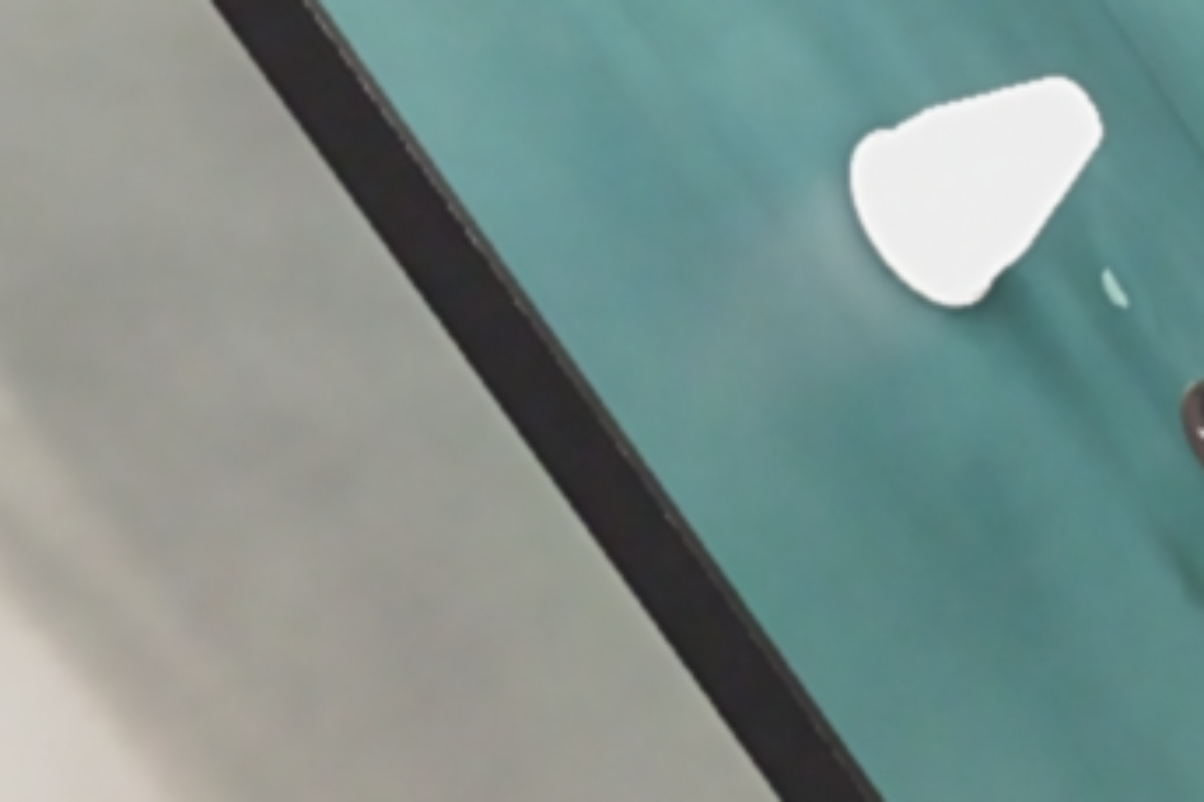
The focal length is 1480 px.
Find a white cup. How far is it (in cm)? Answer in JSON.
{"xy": [1013, 166], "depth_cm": 54.7}
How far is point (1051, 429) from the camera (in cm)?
60.7
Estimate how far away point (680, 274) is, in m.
0.51
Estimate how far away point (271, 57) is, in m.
0.46
